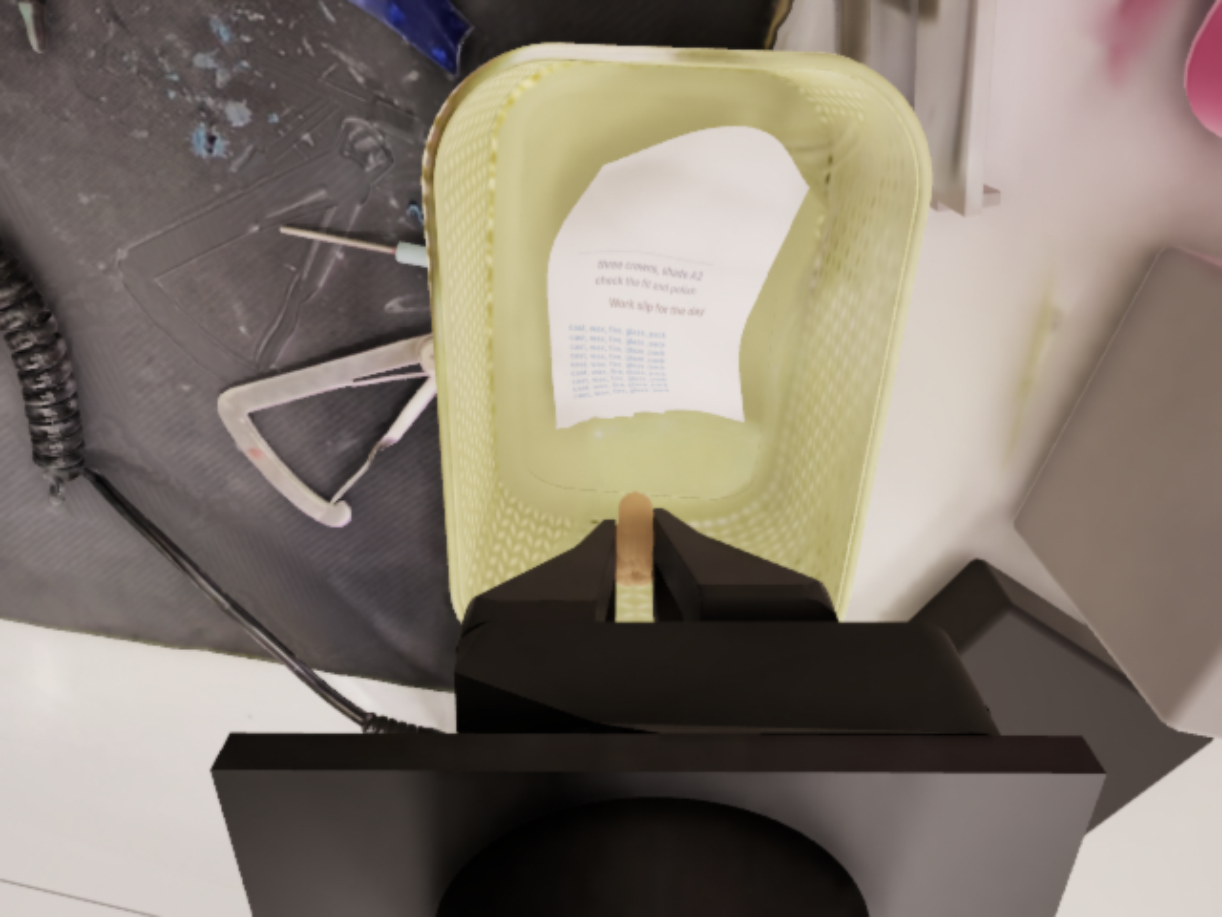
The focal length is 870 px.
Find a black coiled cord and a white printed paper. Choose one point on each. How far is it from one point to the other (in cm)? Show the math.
Black coiled cord: pixel (27, 321), depth ≈ 28.5 cm
White printed paper: pixel (671, 268), depth ≈ 25.6 cm
Gap in the image plane ≈ 20.9 cm
Depth gap = 28.5 − 25.6 = 2.9 cm
Straight-line distance = √(gap in the image plane² + depth gap²) = √(20.9² + 2.9²) = 21.1 cm
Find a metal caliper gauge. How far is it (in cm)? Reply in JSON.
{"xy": [390, 354], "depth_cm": 29.9}
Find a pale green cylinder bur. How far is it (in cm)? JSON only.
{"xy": [415, 256], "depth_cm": 28.1}
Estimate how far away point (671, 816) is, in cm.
9.8
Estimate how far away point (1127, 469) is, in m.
0.281
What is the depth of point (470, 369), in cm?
26.1
